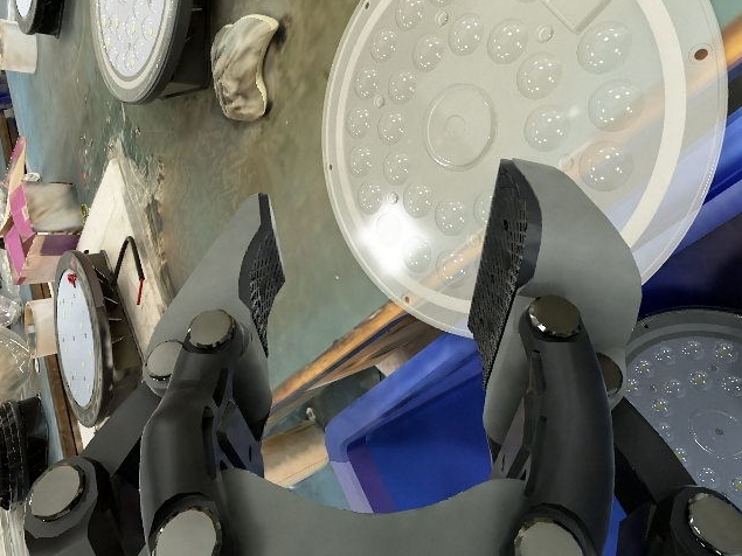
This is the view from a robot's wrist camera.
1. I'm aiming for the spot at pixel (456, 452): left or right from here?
Right.
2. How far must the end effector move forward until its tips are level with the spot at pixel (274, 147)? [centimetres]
Roughly 17.1 cm.
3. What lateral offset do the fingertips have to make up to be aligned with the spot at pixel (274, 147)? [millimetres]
Left by 72 mm.
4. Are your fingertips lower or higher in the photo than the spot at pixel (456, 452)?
Higher.
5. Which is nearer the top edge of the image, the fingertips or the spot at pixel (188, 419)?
The fingertips.
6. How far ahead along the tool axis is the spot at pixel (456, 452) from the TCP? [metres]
Roughly 0.040 m.
